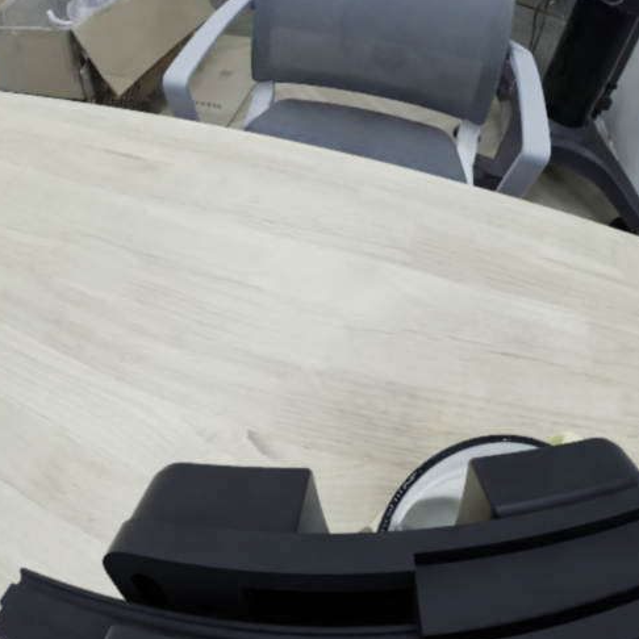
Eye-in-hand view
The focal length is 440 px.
[request] Along the viewing direction, how far away is pixel (82, 87), in inches?
[reply] 43.5 in.
[request] how far pixel (254, 372) from the grey office chair located at (359, 28)
Give it in inches.
[reply] 27.4 in.
[request] Estimate the distance between the camera and pixel (426, 447). Give it in inches.
[reply] 10.4 in.
